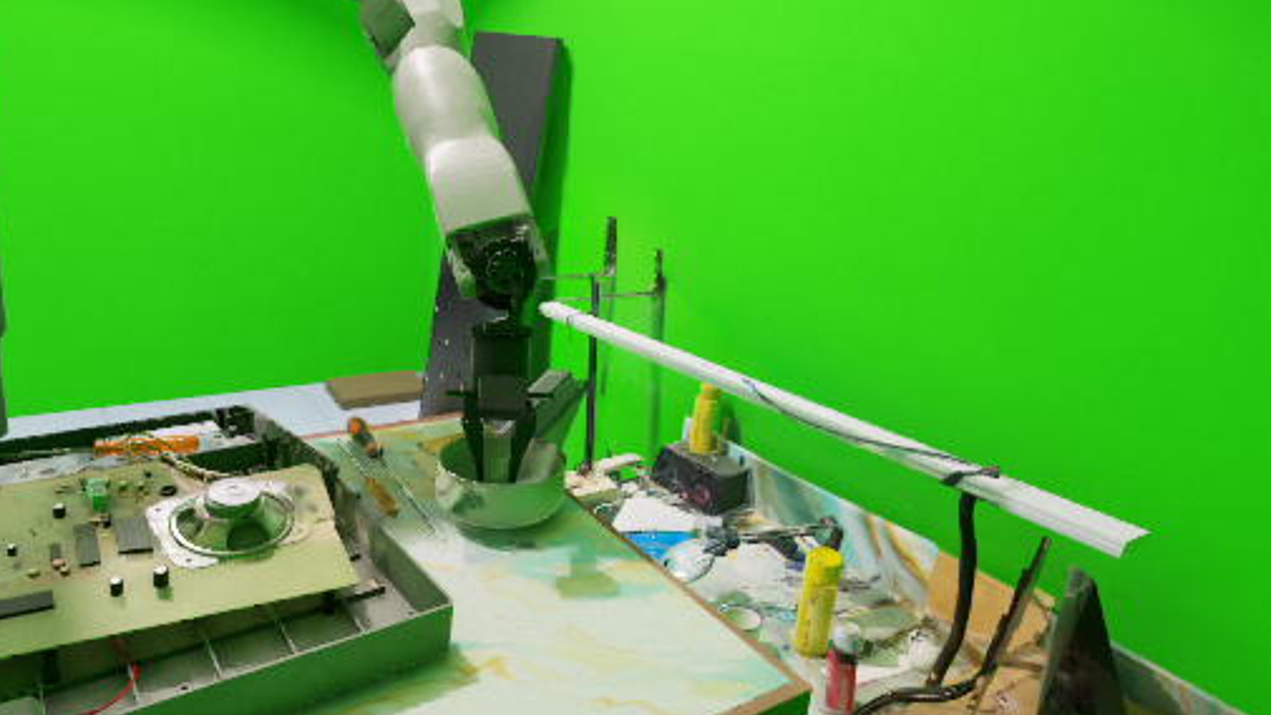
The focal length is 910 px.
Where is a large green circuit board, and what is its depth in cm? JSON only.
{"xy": [28, 565], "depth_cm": 64.1}
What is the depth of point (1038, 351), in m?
1.558
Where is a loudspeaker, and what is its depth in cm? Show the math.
Position in the image: (200, 522)
Edge pixels: (153, 503), (293, 543)
Size in pixels = √((293 − 153)² + (543 − 503)²) = 146 px
Actual size ≈ 11.7 cm
Depth = focal length × actual size ÷ size in pixels = 910 × 11.7 ÷ 146 = 72.9 cm
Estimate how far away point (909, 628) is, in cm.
173.8
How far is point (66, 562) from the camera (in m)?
0.652
